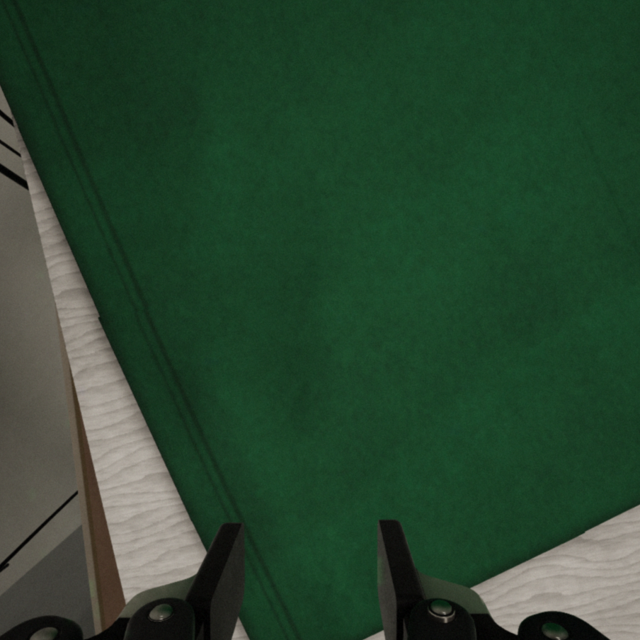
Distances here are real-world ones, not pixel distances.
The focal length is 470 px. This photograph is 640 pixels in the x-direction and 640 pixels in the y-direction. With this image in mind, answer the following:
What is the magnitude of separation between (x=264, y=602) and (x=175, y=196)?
0.166m

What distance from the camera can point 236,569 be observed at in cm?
12.2

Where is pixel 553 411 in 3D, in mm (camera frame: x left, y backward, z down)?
(-93, -187, 37)

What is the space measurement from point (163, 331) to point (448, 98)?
0.476 ft

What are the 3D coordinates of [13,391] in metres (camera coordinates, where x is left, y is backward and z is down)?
(0.670, -1.047, 0.156)

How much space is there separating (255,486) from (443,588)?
102 mm

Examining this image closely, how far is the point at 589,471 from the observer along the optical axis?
187 mm

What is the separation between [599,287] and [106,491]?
0.215 meters

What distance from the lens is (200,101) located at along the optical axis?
0.186m

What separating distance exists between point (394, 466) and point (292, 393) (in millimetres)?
50

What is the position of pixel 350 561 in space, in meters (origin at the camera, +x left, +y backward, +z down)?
(-0.012, -0.189, 0.097)

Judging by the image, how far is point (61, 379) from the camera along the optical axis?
1.045 m

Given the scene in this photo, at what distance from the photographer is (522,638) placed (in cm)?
8.1

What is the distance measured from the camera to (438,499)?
0.617 ft

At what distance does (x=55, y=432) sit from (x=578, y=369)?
112.4 cm

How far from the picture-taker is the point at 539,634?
0.262ft

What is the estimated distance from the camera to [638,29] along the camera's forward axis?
0.183 meters

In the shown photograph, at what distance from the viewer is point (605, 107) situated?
184mm
